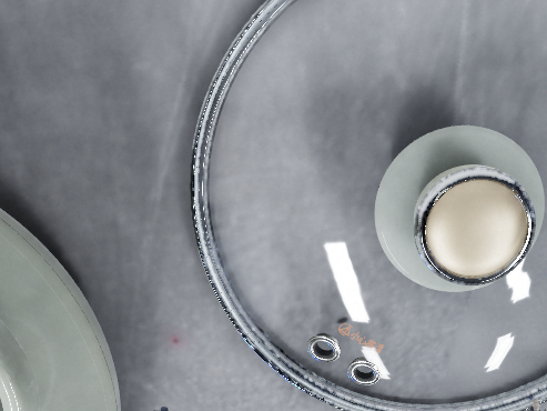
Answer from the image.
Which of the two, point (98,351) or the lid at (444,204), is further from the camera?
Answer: point (98,351)
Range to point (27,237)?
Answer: around 237 millimeters
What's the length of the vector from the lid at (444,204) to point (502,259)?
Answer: around 30 millimeters
